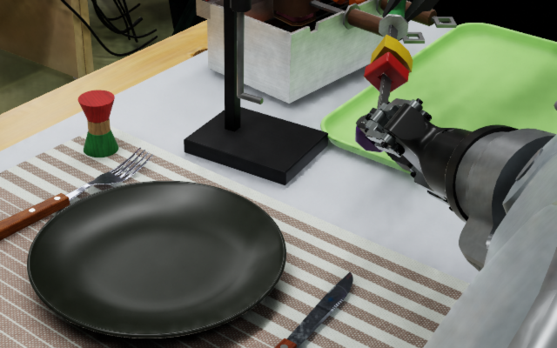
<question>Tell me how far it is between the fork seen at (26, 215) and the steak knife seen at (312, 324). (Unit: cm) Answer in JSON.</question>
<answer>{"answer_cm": 28.2}</answer>
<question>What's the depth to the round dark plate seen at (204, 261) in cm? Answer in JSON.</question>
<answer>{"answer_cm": 75.6}</answer>
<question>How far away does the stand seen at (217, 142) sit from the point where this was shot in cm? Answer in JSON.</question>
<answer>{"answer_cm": 90.6}</answer>
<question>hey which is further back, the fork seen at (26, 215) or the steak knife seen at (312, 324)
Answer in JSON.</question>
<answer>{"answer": "fork"}</answer>
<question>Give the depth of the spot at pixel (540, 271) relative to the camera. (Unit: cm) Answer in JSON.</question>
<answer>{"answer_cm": 13.1}</answer>
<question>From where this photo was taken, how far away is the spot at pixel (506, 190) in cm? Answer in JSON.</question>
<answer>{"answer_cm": 51.8}</answer>
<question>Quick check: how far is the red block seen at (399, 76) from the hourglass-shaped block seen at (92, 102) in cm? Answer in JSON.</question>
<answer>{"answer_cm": 29.9}</answer>
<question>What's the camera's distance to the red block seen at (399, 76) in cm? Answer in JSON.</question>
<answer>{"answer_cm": 80.6}</answer>
